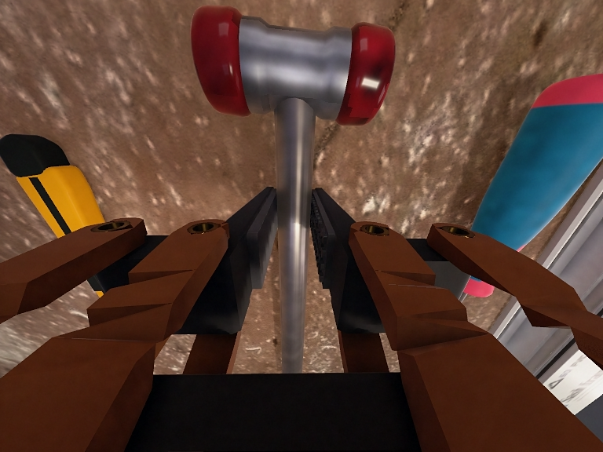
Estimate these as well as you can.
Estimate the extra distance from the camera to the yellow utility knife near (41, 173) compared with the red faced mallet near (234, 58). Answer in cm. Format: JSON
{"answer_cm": 3.7}
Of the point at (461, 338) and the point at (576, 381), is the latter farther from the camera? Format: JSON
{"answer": true}
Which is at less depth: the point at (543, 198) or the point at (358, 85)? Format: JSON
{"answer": "point at (358, 85)"}
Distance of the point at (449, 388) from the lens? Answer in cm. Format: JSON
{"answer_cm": 1.3}
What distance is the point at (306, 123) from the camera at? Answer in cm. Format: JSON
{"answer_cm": 7.5}
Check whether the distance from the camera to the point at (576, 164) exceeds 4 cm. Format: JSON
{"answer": true}
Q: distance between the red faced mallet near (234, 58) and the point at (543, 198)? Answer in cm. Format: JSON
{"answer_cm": 15.5}
